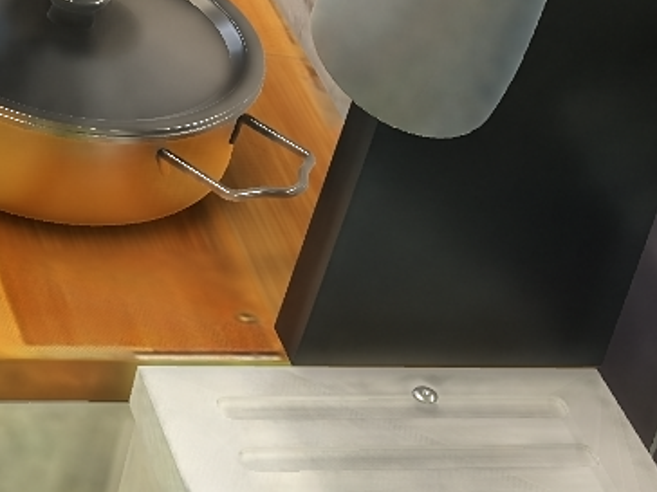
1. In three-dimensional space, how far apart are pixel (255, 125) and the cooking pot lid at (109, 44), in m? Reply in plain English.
Between pixel (255, 125) and the cooking pot lid at (109, 44), the distance is 0.041m.
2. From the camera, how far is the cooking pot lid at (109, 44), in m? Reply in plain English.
The cooking pot lid at (109, 44) appears at a camera distance of 0.653m.
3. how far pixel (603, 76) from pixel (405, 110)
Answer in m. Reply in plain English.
Measured in 3D, the distance from pixel (603, 76) to pixel (405, 110) is 0.138m.
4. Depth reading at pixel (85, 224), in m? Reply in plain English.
Pixel (85, 224) sits 0.640m from the camera.
